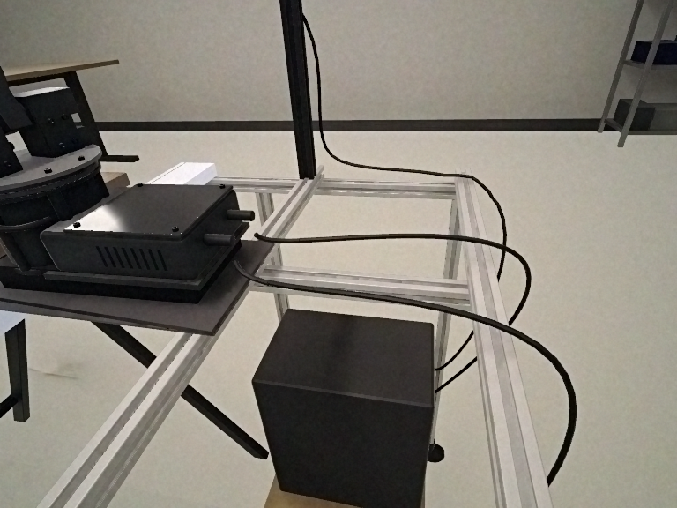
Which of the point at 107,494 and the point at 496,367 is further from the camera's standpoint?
the point at 496,367

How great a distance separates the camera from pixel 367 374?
518 millimetres

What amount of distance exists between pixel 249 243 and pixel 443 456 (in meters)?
0.761

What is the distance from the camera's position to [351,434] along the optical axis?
0.534m

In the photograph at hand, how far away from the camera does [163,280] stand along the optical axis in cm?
27.5

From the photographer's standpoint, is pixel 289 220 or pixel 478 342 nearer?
pixel 478 342

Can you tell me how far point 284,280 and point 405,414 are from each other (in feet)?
0.872

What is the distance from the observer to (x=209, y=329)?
0.852 ft

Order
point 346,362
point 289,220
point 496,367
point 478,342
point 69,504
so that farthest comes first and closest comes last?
point 346,362 > point 289,220 > point 478,342 > point 496,367 > point 69,504

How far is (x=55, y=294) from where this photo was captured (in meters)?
0.305

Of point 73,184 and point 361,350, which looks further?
point 361,350

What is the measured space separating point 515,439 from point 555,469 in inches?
4.65

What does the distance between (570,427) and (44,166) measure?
0.419 metres

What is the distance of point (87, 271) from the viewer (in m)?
0.284

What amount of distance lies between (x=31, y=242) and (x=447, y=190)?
460 mm

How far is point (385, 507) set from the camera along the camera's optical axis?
626 millimetres

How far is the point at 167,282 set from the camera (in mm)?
271

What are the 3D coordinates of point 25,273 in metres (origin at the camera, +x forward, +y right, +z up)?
(0.299, -0.250, -0.016)

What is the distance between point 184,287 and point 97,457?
0.365ft

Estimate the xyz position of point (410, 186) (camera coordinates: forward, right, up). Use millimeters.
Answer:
(530, 102, 96)

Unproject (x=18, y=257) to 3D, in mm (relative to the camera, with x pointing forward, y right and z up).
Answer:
(289, -248, -3)

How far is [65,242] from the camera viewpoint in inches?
10.67

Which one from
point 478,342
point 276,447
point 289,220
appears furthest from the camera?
point 276,447
